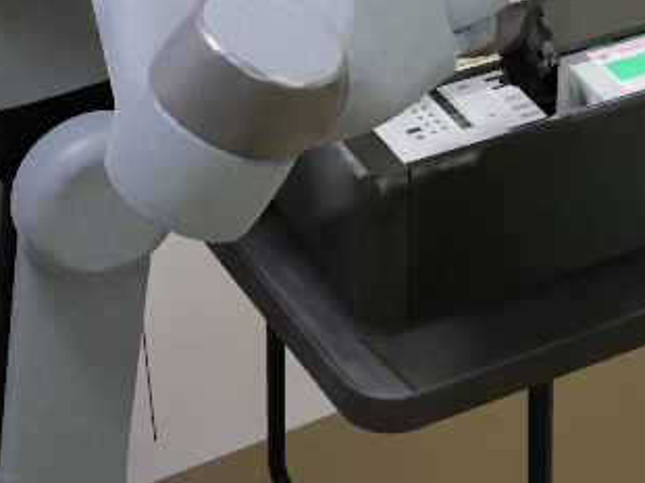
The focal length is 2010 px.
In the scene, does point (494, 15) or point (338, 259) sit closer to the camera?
point (494, 15)

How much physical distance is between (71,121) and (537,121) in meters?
0.369

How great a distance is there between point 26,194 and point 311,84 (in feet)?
1.995

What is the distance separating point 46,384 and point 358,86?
654 millimetres

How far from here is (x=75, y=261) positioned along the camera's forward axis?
1.617m

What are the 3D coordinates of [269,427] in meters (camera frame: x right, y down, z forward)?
(-0.067, 0.235, 2.561)

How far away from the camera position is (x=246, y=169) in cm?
102.2

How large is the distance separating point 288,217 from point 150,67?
69.7cm

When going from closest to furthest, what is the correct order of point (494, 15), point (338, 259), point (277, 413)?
point (494, 15) < point (338, 259) < point (277, 413)

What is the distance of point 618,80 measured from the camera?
164.5 centimetres

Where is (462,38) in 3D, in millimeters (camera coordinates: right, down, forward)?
(94, -135, 1341)

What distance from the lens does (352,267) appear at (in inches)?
63.54

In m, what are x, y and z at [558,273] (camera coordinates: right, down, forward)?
(0.196, 0.027, 1.683)

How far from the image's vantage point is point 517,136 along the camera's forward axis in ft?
5.178

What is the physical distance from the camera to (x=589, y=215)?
1660mm

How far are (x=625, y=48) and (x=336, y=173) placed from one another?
0.921ft

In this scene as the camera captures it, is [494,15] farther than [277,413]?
No

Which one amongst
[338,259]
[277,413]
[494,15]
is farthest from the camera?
[277,413]

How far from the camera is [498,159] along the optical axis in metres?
1.580

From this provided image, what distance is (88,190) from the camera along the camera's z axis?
5.196 feet

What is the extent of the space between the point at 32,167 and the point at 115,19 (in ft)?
1.624

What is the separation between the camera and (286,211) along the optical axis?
5.665ft

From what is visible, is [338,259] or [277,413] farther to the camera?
[277,413]
